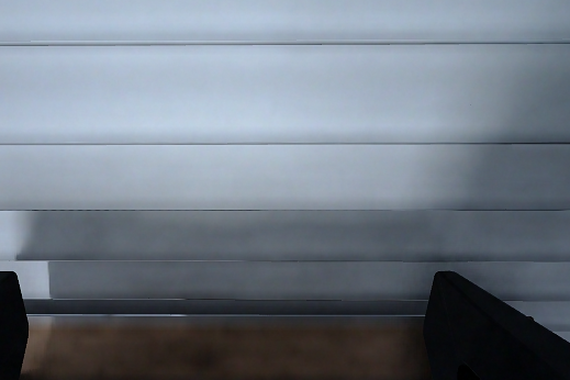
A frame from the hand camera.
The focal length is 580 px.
(1) How big is the sideways gap from the hand to pixel (181,275), and which way? (Unit: millimetres)
Solution: 8 mm left.
(2) if the hand moves 20 mm straight ahead, does it still fall short of pixel (102,327)
Return a boolean.
Solution: False
(3) Checking alignment with pixel (151,267): does the arm go left or right?
Solution: Left.
